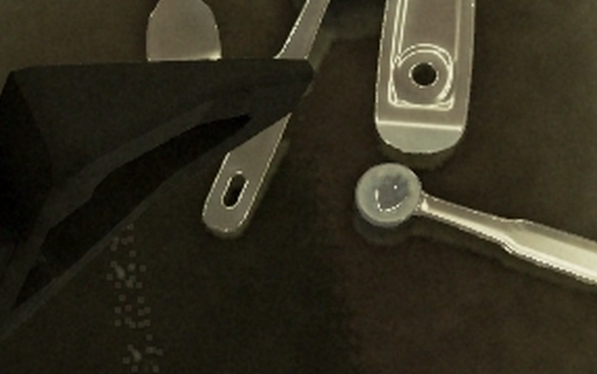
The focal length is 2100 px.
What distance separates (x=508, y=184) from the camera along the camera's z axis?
678 mm

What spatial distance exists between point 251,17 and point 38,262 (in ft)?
1.044

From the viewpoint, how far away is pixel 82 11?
0.701 meters

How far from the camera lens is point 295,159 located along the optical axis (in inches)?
26.81

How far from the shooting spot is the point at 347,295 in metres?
0.663

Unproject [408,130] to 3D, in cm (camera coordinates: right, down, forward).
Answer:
(3.6, -1.8, 68.2)

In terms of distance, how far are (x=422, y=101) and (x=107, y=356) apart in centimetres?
13.2

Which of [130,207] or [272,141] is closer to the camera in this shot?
[130,207]

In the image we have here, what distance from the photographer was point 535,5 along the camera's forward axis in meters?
0.703

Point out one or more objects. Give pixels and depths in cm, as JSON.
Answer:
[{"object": "small silver measuring spoon", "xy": [579, 258], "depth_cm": 66.3}]

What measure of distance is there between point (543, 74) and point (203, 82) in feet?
1.071

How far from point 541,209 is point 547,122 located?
0.031 metres

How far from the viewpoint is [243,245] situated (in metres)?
0.669

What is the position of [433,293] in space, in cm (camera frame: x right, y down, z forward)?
(4.3, 3.4, 66.3)

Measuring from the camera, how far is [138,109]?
366mm

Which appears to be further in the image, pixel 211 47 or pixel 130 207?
pixel 211 47

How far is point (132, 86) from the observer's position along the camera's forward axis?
0.368 meters
